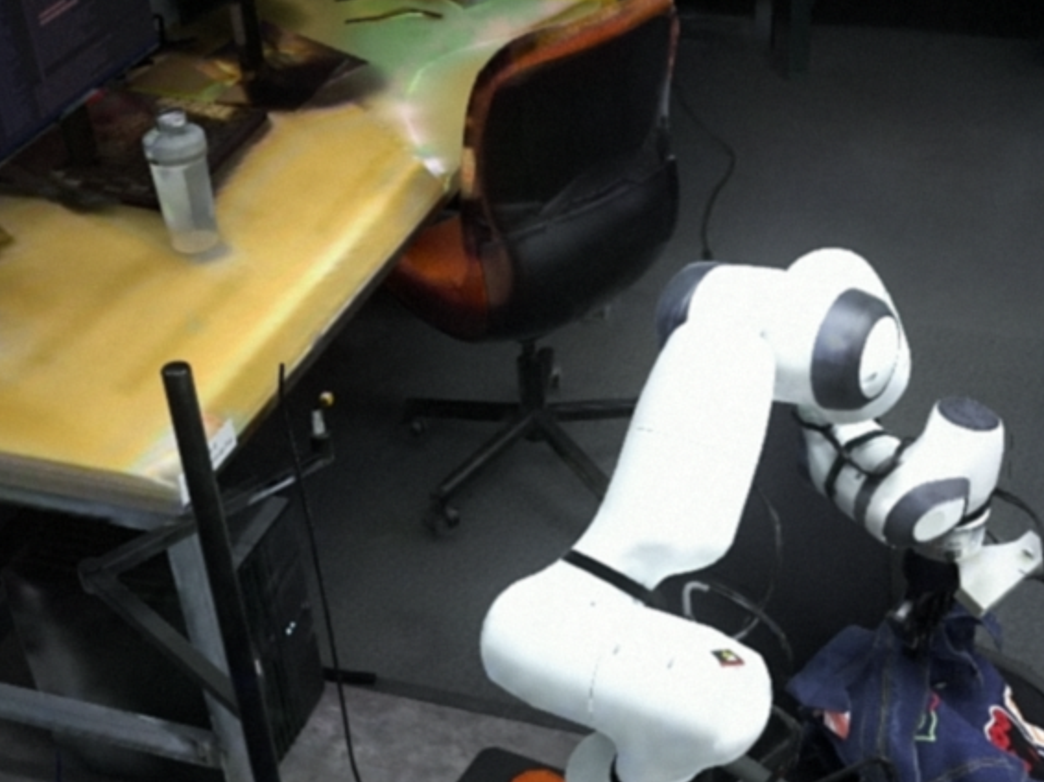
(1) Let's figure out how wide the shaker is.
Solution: 0.09 meters
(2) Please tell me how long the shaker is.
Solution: 0.24 meters
